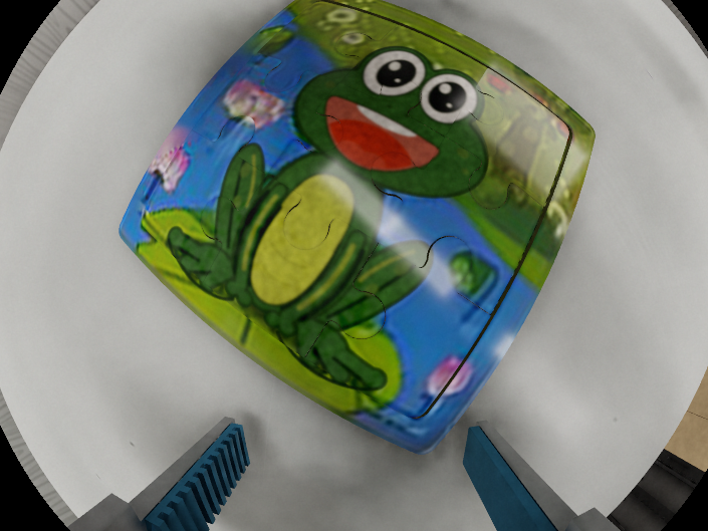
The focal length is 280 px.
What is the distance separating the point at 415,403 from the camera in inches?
3.08

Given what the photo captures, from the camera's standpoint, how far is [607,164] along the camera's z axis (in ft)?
0.264

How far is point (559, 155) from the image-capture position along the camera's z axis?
7.7 centimetres

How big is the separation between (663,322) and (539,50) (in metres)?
0.155

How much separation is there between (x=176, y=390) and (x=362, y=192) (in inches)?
4.12

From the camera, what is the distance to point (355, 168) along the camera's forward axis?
3.18 inches

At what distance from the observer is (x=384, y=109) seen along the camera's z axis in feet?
0.265

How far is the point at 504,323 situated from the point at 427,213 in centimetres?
4.3

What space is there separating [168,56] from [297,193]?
0.121 m

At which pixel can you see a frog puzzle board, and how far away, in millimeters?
(537, 267), 77 millimeters

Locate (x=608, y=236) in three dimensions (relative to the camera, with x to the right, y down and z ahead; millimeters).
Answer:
(106, -12, 80)

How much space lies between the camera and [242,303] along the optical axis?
0.082 metres

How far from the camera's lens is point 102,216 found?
9.2 centimetres

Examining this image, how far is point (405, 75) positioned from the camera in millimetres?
81

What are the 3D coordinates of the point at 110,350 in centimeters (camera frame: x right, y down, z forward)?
(-11.5, 4.1, 9.1)
